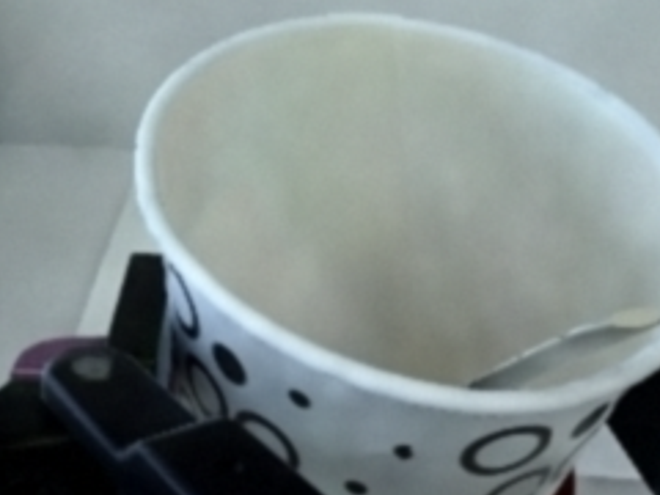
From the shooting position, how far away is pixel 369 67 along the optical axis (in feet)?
0.570

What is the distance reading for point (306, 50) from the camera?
16.7 cm

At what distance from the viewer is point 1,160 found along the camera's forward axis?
47.6 cm

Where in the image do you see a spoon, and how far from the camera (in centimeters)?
[622,320], 9.2 centimeters

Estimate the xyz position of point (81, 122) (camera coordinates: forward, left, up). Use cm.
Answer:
(48.4, 12.9, 6.5)

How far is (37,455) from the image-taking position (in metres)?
0.109

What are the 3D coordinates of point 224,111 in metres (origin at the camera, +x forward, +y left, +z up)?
(0.161, 0.018, 0.023)

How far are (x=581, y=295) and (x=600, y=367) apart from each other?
15mm

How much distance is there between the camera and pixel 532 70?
0.545 ft

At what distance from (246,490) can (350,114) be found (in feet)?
0.340

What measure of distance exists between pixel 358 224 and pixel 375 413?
8.4 cm

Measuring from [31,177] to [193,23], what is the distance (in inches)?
4.37

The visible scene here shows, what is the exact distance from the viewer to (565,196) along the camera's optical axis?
0.557 ft

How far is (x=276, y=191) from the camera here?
18.3 centimetres

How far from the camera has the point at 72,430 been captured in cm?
10.6
